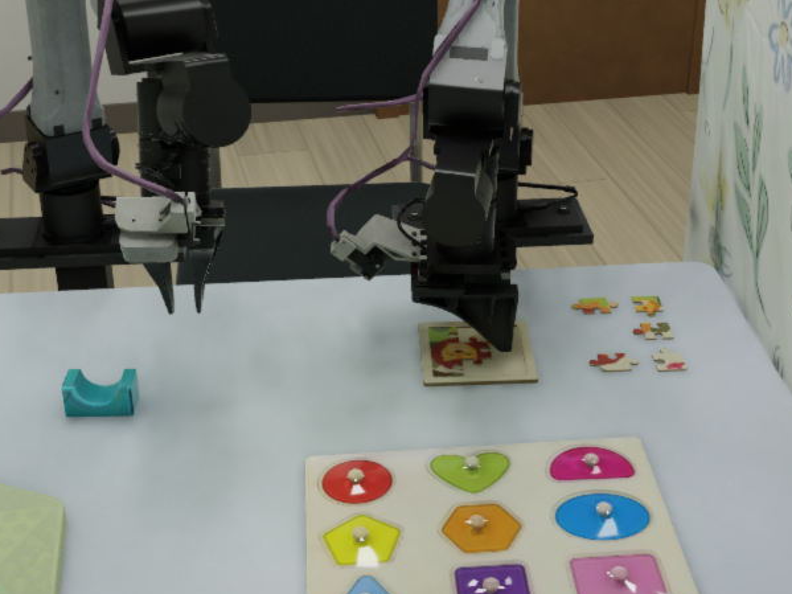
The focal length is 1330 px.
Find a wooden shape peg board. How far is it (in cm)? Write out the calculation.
Position in the image: (557, 535)
Edges: (305, 554), (671, 523)
Apparent size = √((671 − 305)² + (554 − 523)²) = 367 px
Physical size ≈ 29.7 cm
Depth = focal length × physical size / apparent size = 1330 × 29.7 / 367 = 107.6 cm
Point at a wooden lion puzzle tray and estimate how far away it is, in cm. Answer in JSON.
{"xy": [518, 369], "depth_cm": 129.9}
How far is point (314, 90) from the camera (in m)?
2.18
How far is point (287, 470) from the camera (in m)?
1.15
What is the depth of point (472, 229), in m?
1.16
